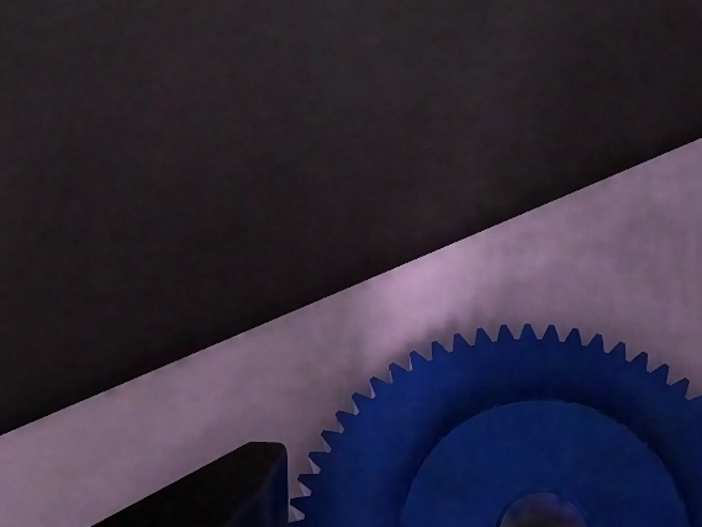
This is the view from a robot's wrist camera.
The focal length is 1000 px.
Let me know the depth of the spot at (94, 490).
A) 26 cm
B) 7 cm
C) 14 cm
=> C) 14 cm
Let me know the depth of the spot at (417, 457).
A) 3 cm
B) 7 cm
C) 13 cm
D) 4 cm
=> C) 13 cm
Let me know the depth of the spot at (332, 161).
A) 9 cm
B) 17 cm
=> B) 17 cm
